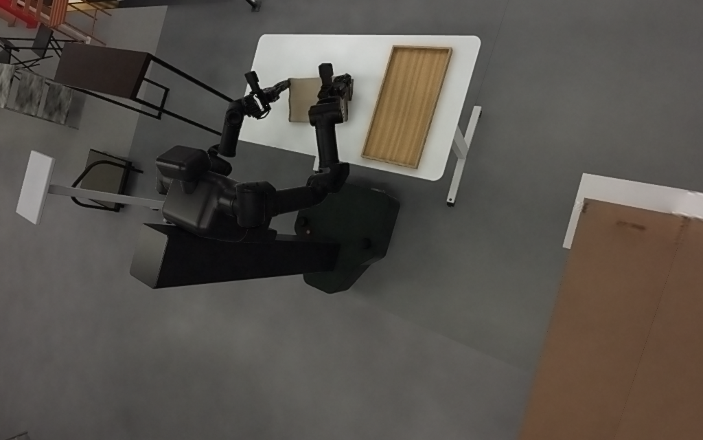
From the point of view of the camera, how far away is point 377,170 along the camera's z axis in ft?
7.58

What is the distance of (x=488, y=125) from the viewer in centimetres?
200.7

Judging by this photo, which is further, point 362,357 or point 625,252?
point 362,357

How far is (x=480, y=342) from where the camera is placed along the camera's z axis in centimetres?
191.0

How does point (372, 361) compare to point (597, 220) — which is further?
point (372, 361)

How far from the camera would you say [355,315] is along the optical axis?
2276mm

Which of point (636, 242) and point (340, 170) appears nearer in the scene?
point (340, 170)

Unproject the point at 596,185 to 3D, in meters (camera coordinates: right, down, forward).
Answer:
(1.292, -0.182, 1.734)

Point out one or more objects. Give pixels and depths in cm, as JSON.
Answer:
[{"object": "wooden tray wall", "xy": [369, 133], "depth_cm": 145.6}]

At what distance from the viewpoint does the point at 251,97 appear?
4.687 feet

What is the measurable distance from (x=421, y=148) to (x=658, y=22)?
151.4 centimetres

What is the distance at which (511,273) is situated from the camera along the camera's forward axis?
1.87 meters

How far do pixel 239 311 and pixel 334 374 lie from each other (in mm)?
977

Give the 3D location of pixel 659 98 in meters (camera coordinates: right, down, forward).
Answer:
(1.547, -0.609, 1.655)

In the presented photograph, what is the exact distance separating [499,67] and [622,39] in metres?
0.60

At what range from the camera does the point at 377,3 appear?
8.012 feet

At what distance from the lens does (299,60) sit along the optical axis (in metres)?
1.69

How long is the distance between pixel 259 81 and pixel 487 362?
202.4 cm
